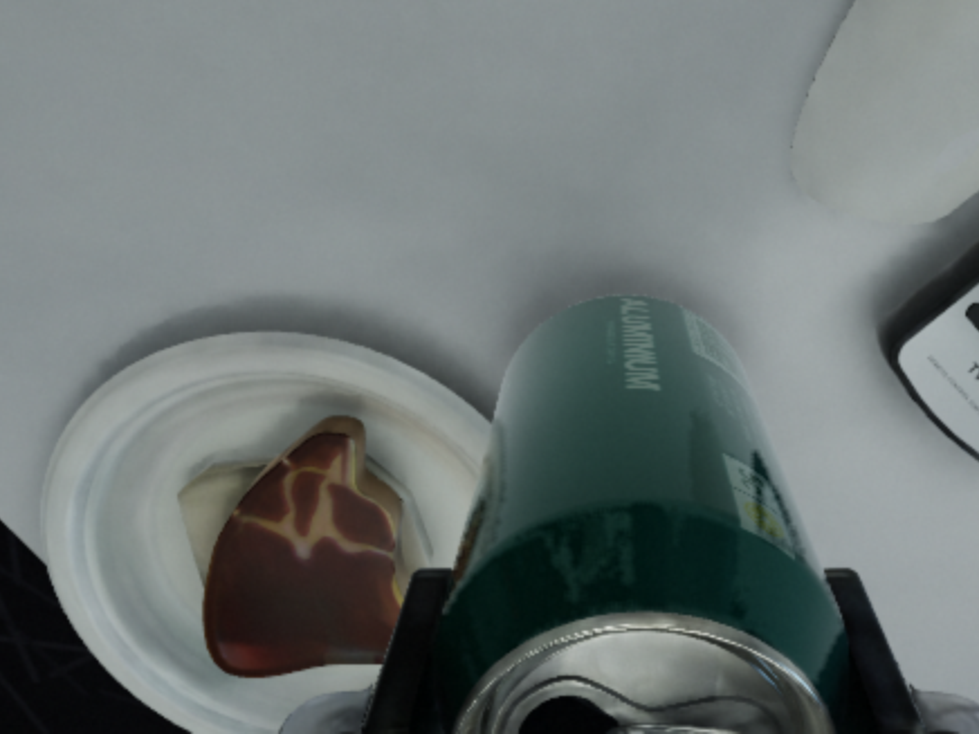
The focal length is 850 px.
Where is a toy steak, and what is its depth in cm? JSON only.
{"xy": [310, 600], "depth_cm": 24.9}
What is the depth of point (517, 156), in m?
0.220
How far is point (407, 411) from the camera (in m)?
0.234
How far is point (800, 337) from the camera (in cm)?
23.8
